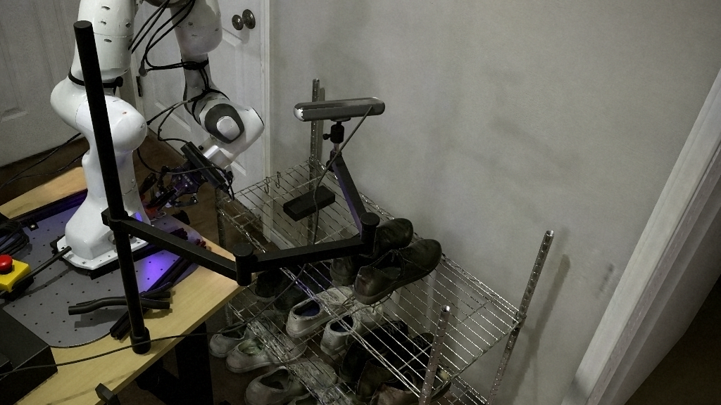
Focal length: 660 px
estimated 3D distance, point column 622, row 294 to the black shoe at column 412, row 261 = 2 ft
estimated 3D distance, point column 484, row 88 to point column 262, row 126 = 2 ft
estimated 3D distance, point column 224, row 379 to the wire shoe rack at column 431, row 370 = 3 ft
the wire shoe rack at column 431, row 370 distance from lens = 5 ft
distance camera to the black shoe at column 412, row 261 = 6 ft
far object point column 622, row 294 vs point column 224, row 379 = point column 224, row 379
